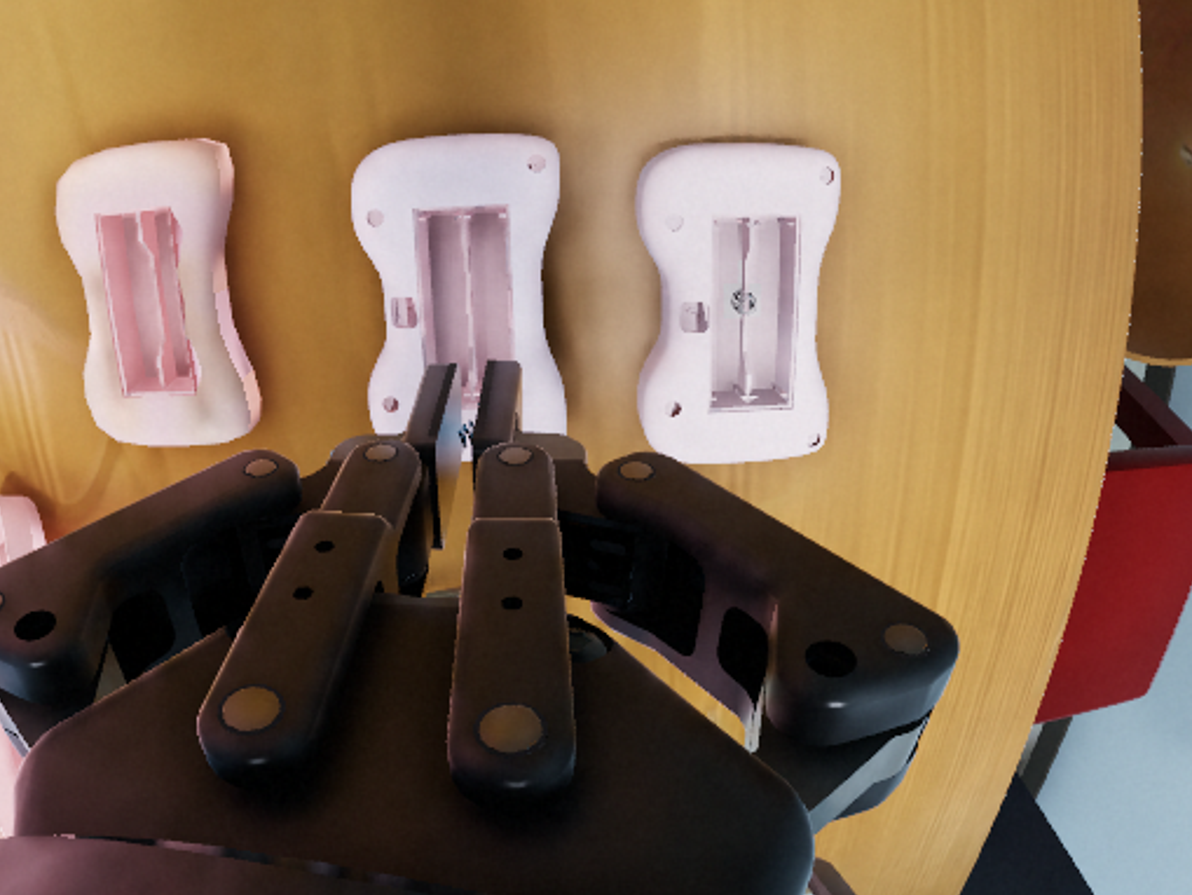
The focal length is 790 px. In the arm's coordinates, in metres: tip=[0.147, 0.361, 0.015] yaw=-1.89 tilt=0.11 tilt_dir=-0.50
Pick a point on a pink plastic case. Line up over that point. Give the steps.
Pink plastic case: at (729, 415)
Going straight down, the gripper lands at: (487, 348)
Gap right in the image: about 0.064 m
Gap up in the image: about -0.015 m
Image right, in the arm's axes = (cos(yaw), sin(yaw)) = (cos(-1.89), sin(-1.89)) = (-0.314, -0.949)
Image up, in the arm's axes = (-sin(yaw), cos(yaw)) = (0.949, -0.314)
Move = gap right * image right + gap up * image up = 0.064 * (-0.314, -0.949) + (-0.015) * (0.949, -0.314) = (-0.034, -0.056) m
New position = tip + move = (0.147, 0.361) + (-0.034, -0.056) = (0.113, 0.305) m
Length of the move = sqrt((-0.034)^2 + (-0.056)^2) = 0.066 m
Lined up already (within 0.02 m)? 0.066 >= 0.02, so no
